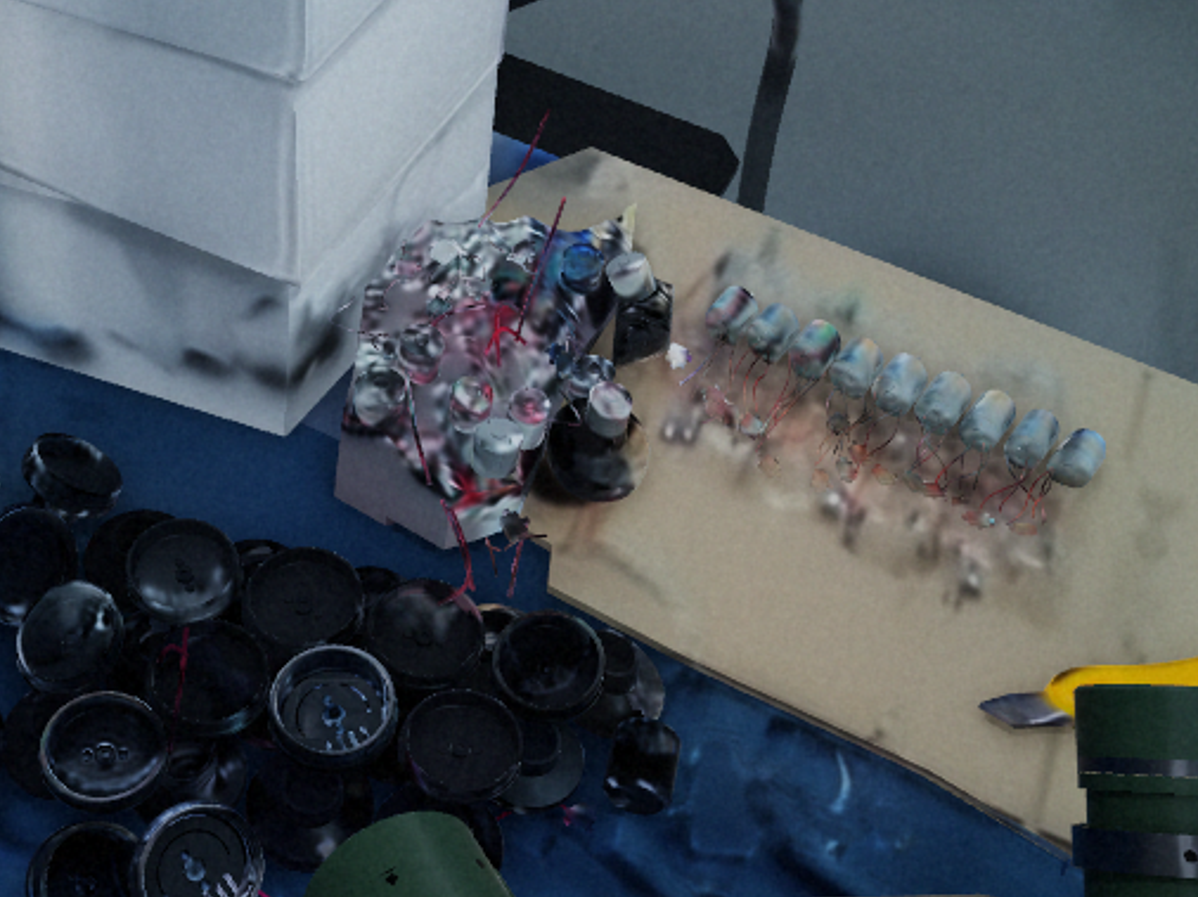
What would you say the width of the black cylinder at pixel (638, 770) is? -> 1.3 inches.
The piled housing at pixel (91, 772) — depth? -> 28.3 inches.
What does the black cylinder at pixel (638, 770) measure lengthwise? -> 1.8 inches.
Distance, the black cylinder at pixel (638, 770) to the piled housing at pixel (91, 772)? -> 10.0 inches.
